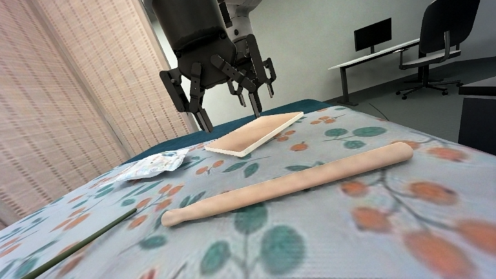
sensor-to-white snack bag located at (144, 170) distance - 27.3 cm
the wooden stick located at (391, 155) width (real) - 1.6 cm
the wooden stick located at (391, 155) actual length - 23.0 cm
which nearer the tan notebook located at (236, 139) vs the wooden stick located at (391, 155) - The wooden stick
